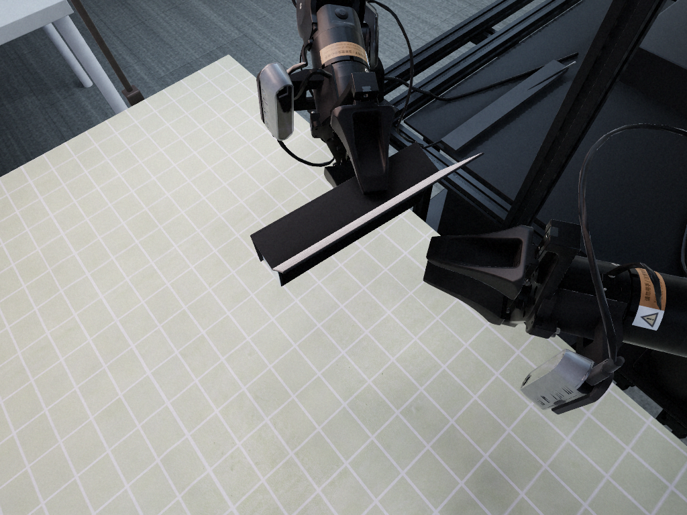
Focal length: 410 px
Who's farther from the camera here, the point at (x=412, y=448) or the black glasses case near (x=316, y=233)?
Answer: The point at (x=412, y=448).
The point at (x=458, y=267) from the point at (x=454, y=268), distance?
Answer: 0.004 m.
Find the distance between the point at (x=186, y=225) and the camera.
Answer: 0.619 m.
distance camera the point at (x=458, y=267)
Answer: 0.310 m.
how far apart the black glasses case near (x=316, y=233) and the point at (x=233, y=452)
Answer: 0.290 m.
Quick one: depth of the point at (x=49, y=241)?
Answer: 0.620 m.
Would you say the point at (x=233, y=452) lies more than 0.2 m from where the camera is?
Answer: Yes.
